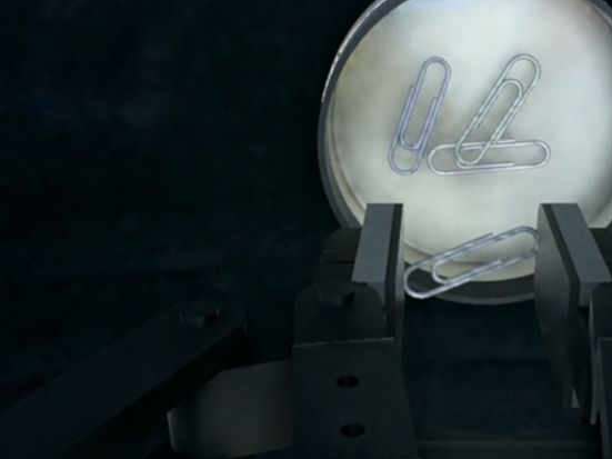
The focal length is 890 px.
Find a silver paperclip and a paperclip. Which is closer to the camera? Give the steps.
Silver paperclip: at (467, 276), depth ≈ 17.2 cm
Paperclip: at (493, 137), depth ≈ 20.0 cm
Compare the depths: 17.2 < 20.0
Answer: silver paperclip
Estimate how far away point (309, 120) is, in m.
0.203
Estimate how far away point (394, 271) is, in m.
0.137
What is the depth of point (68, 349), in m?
0.224
